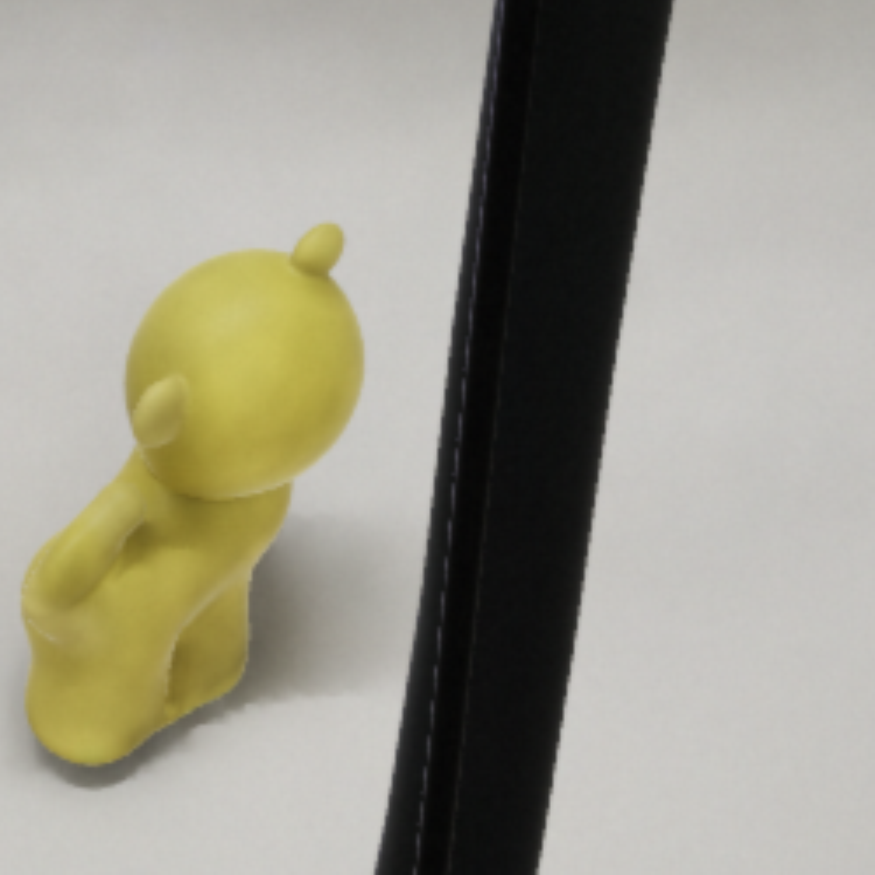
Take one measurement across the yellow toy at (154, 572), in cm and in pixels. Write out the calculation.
True span ≈ 9.9 cm
Opposite edges: (74, 762), (298, 238)
Span in the image = sqrt((298 - 74)^2 + (762 - 238)^2) = 570 px
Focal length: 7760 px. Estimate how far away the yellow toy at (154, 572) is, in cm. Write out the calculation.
Distance = focal length * true span / span in the image = 7760 * 9.9 / 570 = 134.8 cm
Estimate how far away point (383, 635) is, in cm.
138.2
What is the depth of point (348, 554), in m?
1.394
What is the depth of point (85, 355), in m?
1.421
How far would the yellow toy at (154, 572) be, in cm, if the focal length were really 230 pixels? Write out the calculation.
Distance = focal length * true span / span in the image = 230 * 9.9 / 570 = 4.0 cm
